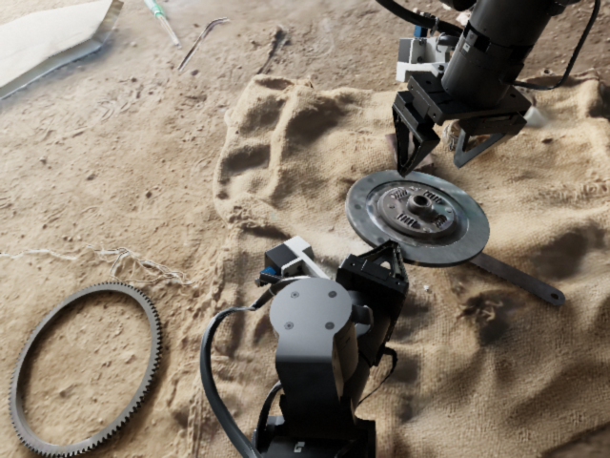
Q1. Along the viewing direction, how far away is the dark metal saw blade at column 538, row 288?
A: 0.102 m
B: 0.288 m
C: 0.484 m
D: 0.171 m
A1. C: 0.484 m

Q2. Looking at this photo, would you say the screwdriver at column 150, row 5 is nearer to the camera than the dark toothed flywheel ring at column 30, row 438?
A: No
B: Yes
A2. A: No

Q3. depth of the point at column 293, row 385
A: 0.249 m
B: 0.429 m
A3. A: 0.249 m

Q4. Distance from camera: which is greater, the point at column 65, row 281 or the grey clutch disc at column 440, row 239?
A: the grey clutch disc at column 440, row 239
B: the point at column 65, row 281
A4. B: the point at column 65, row 281

